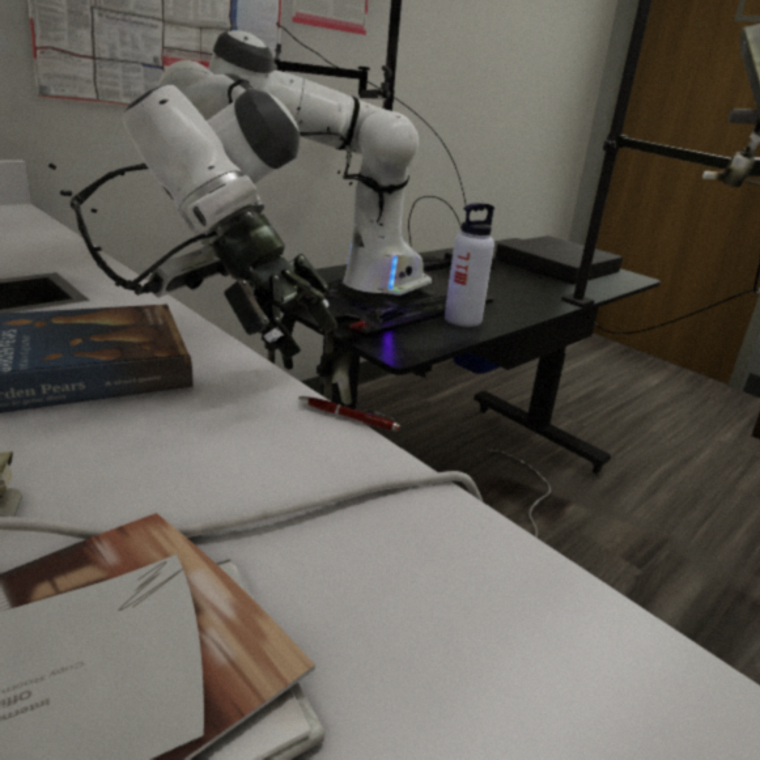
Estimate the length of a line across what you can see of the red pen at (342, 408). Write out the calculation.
Physical size ~ 13.3 cm
Edge pixels: (300, 396), (400, 426)
Apparent size = sqrt((400 - 300)**2 + (426 - 396)**2) = 104 px
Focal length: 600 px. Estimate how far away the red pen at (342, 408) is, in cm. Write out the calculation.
Depth = focal length * physical size / apparent size = 600 * 13.3 / 104 = 76.7 cm
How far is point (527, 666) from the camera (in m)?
0.439
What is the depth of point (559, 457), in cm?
230.0
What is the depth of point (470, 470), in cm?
215.8
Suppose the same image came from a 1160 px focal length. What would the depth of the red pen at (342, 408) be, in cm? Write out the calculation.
Depth = focal length * physical size / apparent size = 1160 * 13.3 / 104 = 148.3 cm
